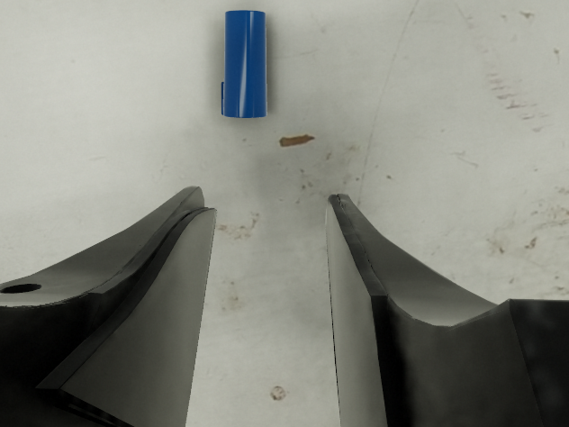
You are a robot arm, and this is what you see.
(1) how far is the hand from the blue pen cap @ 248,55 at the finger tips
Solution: Looks like 55 mm.
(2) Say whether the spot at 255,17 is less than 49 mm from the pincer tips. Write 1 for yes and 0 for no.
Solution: 0
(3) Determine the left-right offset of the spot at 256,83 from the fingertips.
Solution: 5 mm left or so.
